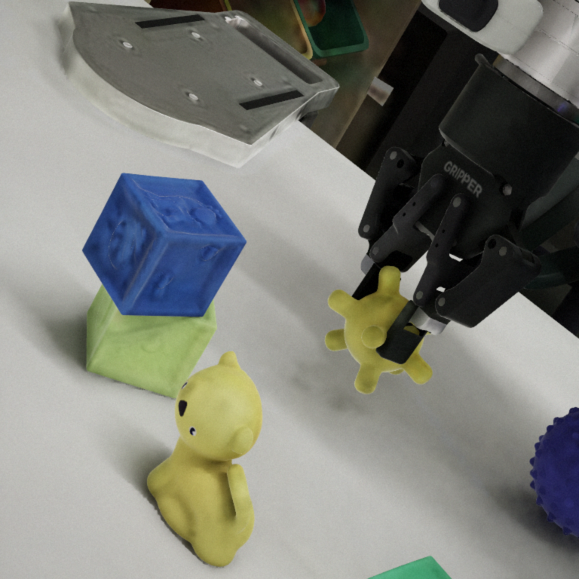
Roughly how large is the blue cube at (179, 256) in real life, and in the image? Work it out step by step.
Physical size ≈ 7.3 cm
Endpoints: (100, 215), (224, 280)
Apparent size = √((224 − 100)² + (280 − 215)²) = 140 px
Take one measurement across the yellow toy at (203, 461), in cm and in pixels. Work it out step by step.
Physical size ≈ 9.1 cm
Endpoints: (196, 554), (211, 366)
Apparent size = √((211 − 196)² + (554 − 366)²) = 189 px
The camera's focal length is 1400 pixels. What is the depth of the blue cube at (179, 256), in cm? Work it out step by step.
Distance from the camera = focal length × physical size / apparent size = 1400 × 7.3 / 140 = 73.0 cm
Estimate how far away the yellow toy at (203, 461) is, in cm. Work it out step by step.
Distance from the camera = focal length × physical size / apparent size = 1400 × 9.1 / 189 = 67.4 cm
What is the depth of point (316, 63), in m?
2.426
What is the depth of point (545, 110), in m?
0.768
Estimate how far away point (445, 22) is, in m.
2.652
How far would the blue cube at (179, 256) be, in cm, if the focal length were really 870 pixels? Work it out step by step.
Distance from the camera = focal length × physical size / apparent size = 870 × 7.3 / 140 = 45.4 cm
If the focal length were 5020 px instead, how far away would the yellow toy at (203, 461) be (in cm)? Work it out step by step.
Distance from the camera = focal length × physical size / apparent size = 5020 × 9.1 / 189 = 241.7 cm
